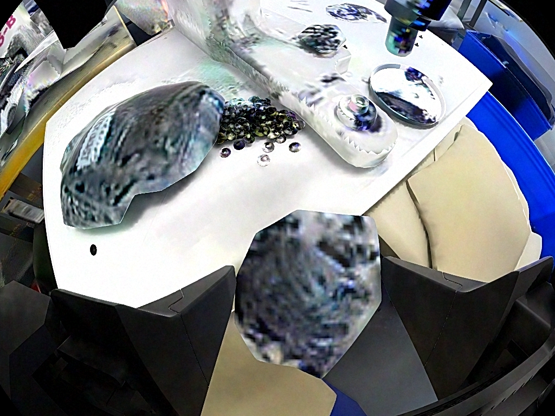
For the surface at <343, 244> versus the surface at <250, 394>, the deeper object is the surface at <250, 394>.
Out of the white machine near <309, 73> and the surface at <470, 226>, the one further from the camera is the surface at <470, 226>.
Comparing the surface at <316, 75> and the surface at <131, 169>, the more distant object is the surface at <316, 75>.
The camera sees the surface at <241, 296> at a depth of 4.2 inches.
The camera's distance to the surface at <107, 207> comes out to 5.0 inches.
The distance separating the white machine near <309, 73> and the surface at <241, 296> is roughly 6.7 inches.
